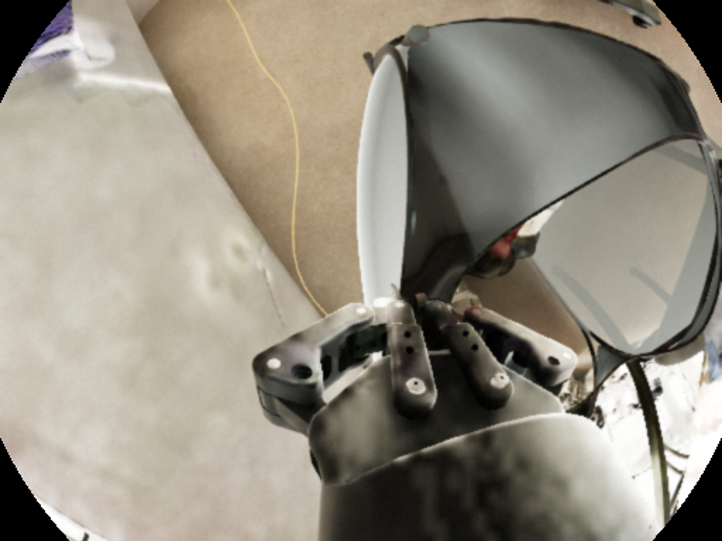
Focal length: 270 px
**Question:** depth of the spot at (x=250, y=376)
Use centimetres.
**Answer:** About 40.3 cm.

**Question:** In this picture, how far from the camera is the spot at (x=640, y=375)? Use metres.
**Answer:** About 0.317 m.

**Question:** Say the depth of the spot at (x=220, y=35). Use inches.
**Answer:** About 18.6 in.

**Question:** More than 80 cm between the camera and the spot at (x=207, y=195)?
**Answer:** No.

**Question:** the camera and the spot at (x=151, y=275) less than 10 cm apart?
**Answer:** No.

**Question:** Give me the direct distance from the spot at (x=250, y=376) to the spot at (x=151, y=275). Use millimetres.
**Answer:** About 224 mm.

